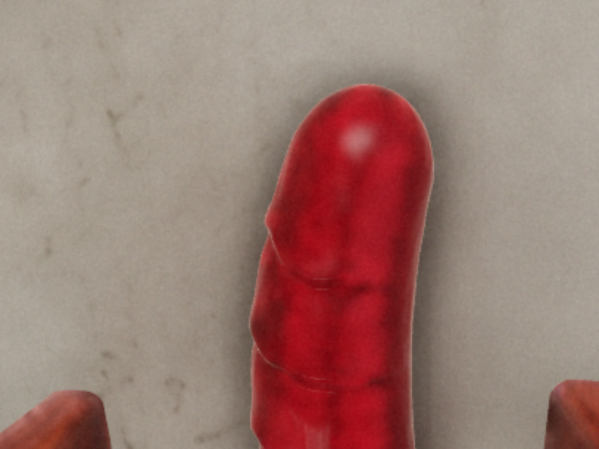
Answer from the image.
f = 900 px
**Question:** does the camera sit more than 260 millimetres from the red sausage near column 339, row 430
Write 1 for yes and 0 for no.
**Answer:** 0

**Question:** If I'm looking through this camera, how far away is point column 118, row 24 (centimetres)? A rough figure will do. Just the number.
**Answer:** 18

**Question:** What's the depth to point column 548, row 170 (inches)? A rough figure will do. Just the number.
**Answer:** 7

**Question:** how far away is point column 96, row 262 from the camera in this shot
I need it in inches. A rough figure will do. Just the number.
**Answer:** 7

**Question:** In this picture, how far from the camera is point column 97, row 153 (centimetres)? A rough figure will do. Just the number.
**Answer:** 18

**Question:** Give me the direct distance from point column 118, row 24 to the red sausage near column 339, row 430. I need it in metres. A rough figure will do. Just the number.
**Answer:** 0.09

